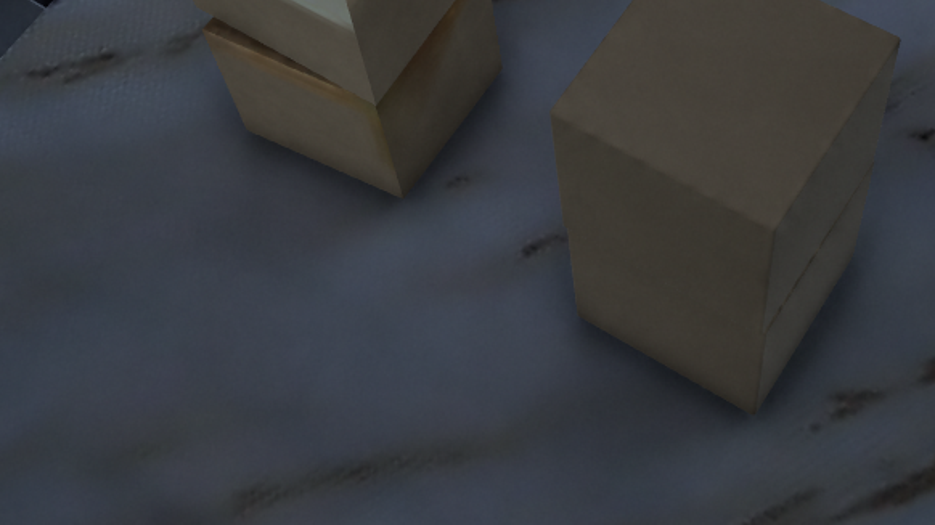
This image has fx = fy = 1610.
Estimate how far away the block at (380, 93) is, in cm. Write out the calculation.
True span ≈ 8.5 cm
Edge pixels: (242, 121), (501, 69)
Apparent span = √((501 - 242)² + (121 - 69)²) = 264 px
Depth = focal length × true span / apparent span = 1610 × 8.5 / 264 = 51.8 cm
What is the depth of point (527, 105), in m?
0.523
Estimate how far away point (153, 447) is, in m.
0.480
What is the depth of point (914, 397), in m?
0.458
